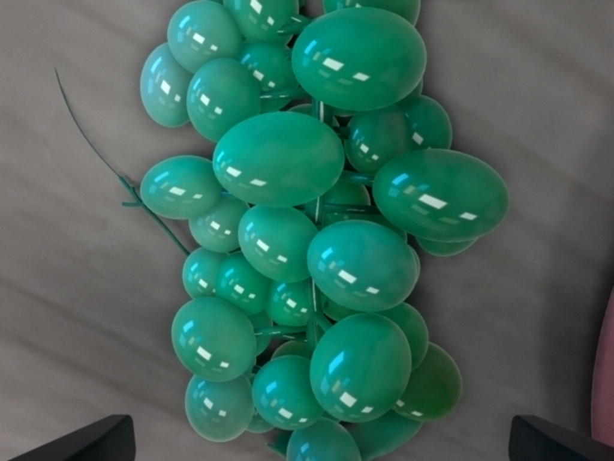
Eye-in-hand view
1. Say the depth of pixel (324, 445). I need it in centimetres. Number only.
10.6
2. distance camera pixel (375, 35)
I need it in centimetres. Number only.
7.0
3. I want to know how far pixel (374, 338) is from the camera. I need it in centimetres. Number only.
8.4
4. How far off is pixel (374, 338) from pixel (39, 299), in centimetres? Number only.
8.8
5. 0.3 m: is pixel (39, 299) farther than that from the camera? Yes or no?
no
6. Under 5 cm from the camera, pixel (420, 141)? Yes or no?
no
